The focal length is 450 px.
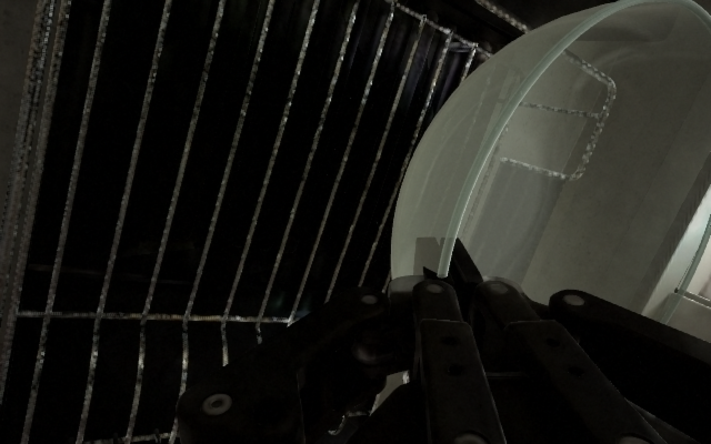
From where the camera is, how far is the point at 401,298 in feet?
0.42

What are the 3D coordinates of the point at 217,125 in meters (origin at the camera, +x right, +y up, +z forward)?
(-0.088, 0.061, 0.284)

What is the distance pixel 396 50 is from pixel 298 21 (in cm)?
7.9

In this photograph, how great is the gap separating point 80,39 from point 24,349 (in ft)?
0.63

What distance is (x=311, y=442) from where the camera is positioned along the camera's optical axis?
0.340ft

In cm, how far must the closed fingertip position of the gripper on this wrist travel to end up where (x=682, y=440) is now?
9.7

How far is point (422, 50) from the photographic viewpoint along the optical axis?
339 mm

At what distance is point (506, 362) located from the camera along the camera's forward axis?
103 mm

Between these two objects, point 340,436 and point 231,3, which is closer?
point 231,3

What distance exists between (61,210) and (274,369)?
230 mm

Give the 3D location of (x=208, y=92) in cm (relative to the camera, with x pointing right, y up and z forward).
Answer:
(-9.0, 7.9, 27.4)

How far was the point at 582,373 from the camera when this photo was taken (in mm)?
85

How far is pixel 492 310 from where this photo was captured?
0.368ft

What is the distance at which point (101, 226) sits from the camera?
0.27m

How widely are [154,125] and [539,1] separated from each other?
0.24 m

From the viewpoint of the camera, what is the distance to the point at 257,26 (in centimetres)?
27.6

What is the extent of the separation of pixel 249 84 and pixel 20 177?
5.05 inches

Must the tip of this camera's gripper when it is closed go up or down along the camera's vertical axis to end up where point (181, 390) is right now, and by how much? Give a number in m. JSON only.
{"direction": "down", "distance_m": 0.085}

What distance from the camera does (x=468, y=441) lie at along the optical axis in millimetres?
68

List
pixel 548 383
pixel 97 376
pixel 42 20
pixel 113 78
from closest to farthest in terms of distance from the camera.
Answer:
pixel 548 383 < pixel 42 20 < pixel 113 78 < pixel 97 376

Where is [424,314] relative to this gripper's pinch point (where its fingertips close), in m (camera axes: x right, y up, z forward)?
(-0.013, -0.007, -0.059)

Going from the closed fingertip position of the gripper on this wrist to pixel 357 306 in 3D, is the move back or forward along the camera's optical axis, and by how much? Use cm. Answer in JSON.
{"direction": "back", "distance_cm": 5.5}

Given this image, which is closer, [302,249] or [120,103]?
[120,103]

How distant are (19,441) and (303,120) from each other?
287mm

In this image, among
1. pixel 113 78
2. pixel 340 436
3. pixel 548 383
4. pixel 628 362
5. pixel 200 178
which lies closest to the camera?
pixel 548 383

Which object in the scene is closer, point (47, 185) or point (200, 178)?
point (47, 185)

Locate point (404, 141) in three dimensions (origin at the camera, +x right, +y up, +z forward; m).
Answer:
(0.040, 0.065, 0.363)
